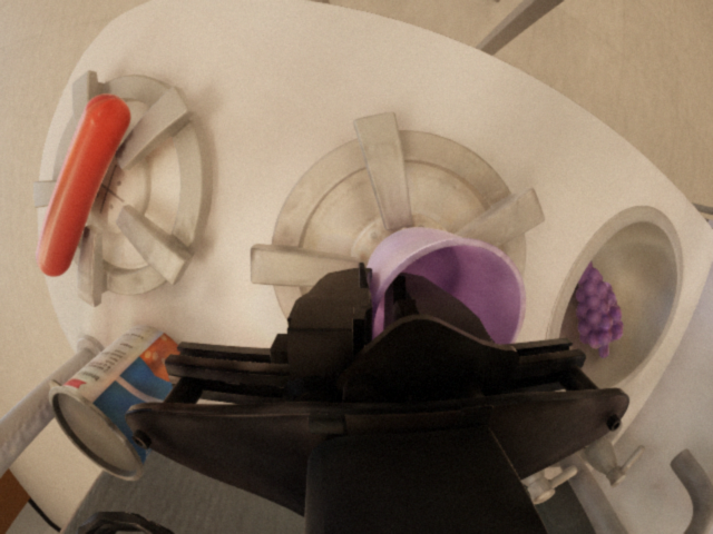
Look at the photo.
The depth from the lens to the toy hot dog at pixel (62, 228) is 10.6 cm.
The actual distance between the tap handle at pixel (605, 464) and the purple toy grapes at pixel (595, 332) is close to 12.0 cm.
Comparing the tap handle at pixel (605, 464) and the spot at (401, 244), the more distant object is the tap handle at pixel (605, 464).
